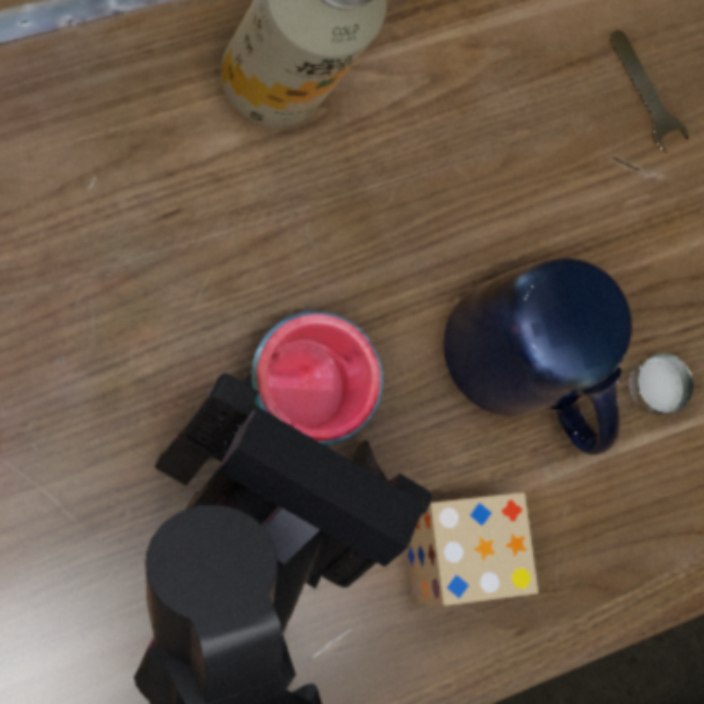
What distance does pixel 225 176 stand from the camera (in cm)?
91.3

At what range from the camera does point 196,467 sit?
32.19 inches

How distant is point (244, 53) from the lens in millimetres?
856

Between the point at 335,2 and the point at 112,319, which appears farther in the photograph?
the point at 112,319

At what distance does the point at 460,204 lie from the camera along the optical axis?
95.1cm

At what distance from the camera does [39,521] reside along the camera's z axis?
854 mm

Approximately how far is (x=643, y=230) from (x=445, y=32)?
0.179 m

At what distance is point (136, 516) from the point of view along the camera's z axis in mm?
869

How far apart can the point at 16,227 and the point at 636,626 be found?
44.0cm

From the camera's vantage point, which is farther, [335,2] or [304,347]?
[304,347]

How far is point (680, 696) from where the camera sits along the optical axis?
1878 mm

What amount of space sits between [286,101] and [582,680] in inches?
45.38

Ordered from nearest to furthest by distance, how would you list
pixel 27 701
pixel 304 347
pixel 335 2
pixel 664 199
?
pixel 335 2
pixel 27 701
pixel 304 347
pixel 664 199

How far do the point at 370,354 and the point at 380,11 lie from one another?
0.630 ft

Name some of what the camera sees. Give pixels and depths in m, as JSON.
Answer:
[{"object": "bottle cap", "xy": [675, 384], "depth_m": 0.970}, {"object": "pink stacking cup", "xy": [330, 380], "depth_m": 0.904}, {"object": "wooden cube", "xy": [464, 535], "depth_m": 0.859}, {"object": "spanner", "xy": [617, 40], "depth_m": 0.995}, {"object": "dark blue cup", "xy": [555, 349], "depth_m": 0.837}]

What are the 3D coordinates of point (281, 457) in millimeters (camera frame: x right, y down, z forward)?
(-32, 47, 693)

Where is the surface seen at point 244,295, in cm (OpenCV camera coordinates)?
(-6.3, -3.3, 90.5)

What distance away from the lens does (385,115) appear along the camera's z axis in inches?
37.25
